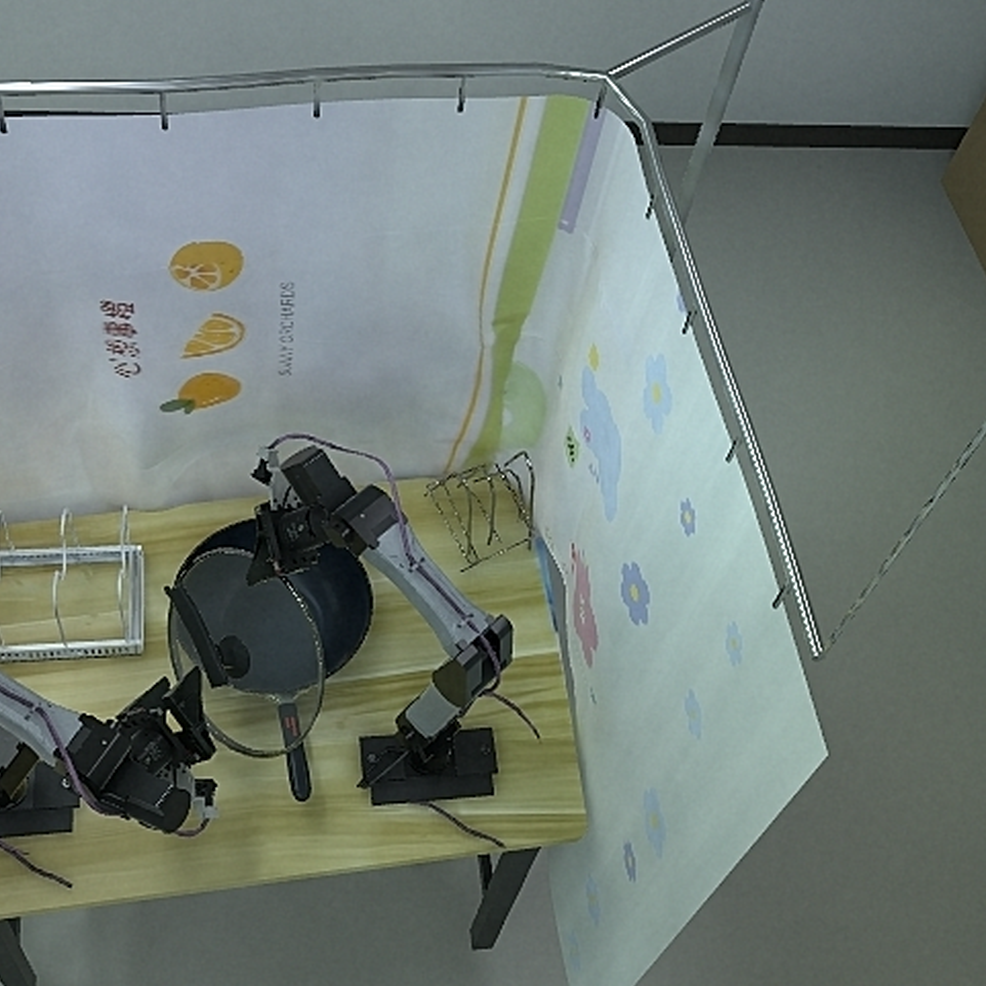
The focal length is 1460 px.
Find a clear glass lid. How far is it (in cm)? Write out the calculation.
Location: (257, 687)
Edge pixels: (198, 557), (293, 747)
Span in the image = √((293 − 198)² + (747 − 557)²) = 212 px
Actual span ≈ 30.5 cm
Depth = focal length × actual span ÷ span in the image = 1460 × 30.5 ÷ 212 = 210.0 cm
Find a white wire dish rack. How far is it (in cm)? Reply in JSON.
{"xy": [85, 556], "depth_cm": 234.9}
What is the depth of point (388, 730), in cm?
228.9
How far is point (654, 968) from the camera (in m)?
2.90
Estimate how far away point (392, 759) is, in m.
2.25
